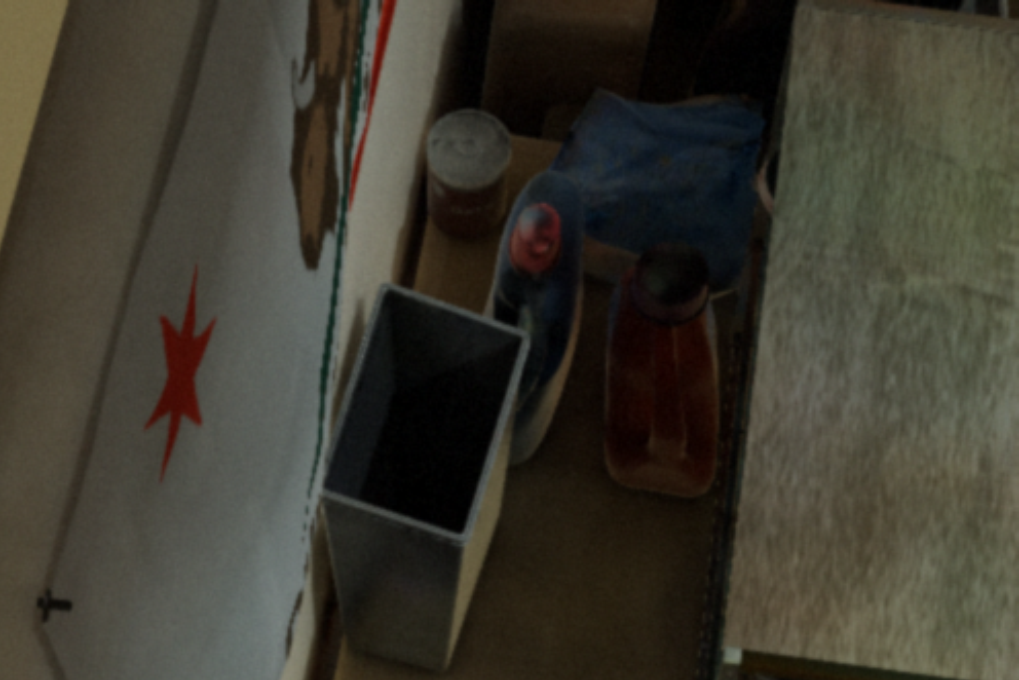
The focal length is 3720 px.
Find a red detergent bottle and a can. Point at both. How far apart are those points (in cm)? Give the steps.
Red detergent bottle: pixel (662, 397), depth ≈ 351.7 cm
Can: pixel (457, 216), depth ≈ 376.6 cm
Gap across the image ≈ 26.7 cm
Depth gap = 376.6 - 351.7 = 24.9 cm
Distance = √(gap across the image² + depth gap²) = √(26.7² + 24.9²) = 36.5 cm
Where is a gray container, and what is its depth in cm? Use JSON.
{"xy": [413, 356], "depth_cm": 346.5}
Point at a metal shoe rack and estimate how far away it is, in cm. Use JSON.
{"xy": [841, 461], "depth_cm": 300.3}
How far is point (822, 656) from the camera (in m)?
2.932
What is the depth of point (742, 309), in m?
3.685
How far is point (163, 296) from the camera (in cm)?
213.5
